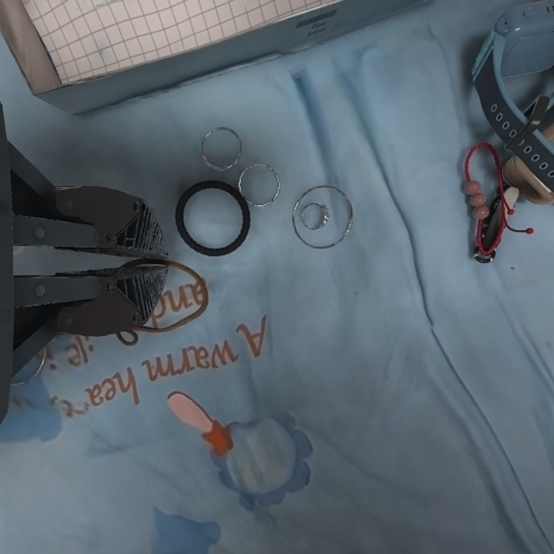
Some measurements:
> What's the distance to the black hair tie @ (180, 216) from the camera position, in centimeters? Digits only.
22.6
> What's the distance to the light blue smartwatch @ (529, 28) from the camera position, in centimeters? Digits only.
16.2
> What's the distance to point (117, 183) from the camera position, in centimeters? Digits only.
23.1
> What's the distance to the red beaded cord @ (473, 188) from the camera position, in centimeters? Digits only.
20.3
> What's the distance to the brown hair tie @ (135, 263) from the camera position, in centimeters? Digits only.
19.4
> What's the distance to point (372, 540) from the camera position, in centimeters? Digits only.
20.8
